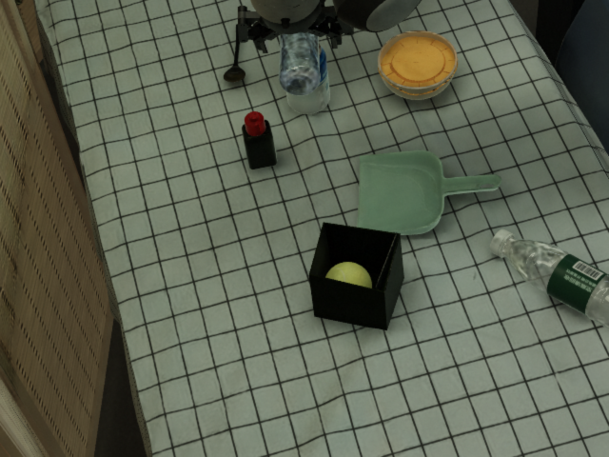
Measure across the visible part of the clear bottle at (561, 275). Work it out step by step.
Physical size ≈ 6.0 cm
Opposite edges: (551, 296), (573, 255)
Size in pixels = √((573 − 551)² + (296 − 255)²) = 47 px
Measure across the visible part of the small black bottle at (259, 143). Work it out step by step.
Physical size ≈ 4.2 cm
Opposite edges: (244, 147), (273, 141)
Size in pixels = √((273 − 244)² + (147 − 141)²) = 30 px
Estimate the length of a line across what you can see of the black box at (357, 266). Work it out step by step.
Physical size ≈ 12.9 cm
Opposite edges: (348, 323), (364, 228)
Size in pixels = √((364 − 348)² + (323 − 228)²) = 96 px
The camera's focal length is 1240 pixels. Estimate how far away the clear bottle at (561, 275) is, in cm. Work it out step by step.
Distance from the camera = focal length × physical size / size in pixels = 1240 × 6.0 / 47 = 158.3 cm
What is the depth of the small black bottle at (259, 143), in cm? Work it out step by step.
Distance from the camera = focal length × physical size / size in pixels = 1240 × 4.2 / 30 = 173.6 cm
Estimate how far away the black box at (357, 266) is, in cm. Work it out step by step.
Distance from the camera = focal length × physical size / size in pixels = 1240 × 12.9 / 96 = 166.6 cm
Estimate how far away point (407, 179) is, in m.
1.772
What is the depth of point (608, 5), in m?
2.013
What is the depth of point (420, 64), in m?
1.838
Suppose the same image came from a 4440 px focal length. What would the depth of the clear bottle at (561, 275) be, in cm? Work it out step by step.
Distance from the camera = focal length × physical size / size in pixels = 4440 × 6.0 / 47 = 566.8 cm
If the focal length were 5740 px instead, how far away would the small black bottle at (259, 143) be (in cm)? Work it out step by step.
Distance from the camera = focal length × physical size / size in pixels = 5740 × 4.2 / 30 = 803.6 cm
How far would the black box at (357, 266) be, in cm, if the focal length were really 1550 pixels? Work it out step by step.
Distance from the camera = focal length × physical size / size in pixels = 1550 × 12.9 / 96 = 208.3 cm
